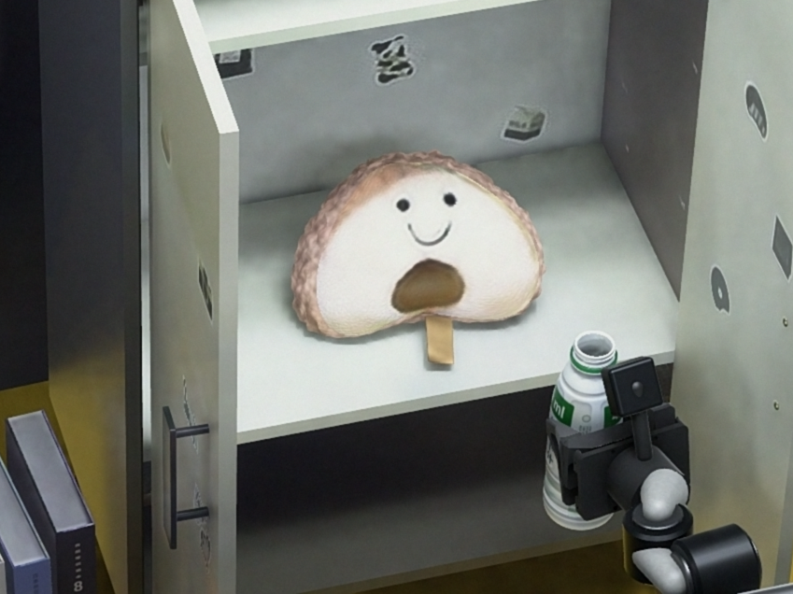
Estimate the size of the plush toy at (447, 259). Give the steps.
Real size ≈ 21.2 cm
Edges: (307, 224), (540, 282)
Size in pixels = sqrt((540 - 307)^2 + (282 - 224)^2) = 240 px
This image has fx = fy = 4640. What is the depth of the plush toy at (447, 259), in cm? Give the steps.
Depth = focal length * real size / size in pixels = 4640 * 21.2 / 240 = 409.9 cm
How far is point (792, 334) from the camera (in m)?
3.794
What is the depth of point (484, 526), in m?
4.210
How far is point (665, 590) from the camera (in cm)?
374.3
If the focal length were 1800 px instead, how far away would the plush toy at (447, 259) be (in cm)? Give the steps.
Depth = focal length * real size / size in pixels = 1800 * 21.2 / 240 = 159.0 cm
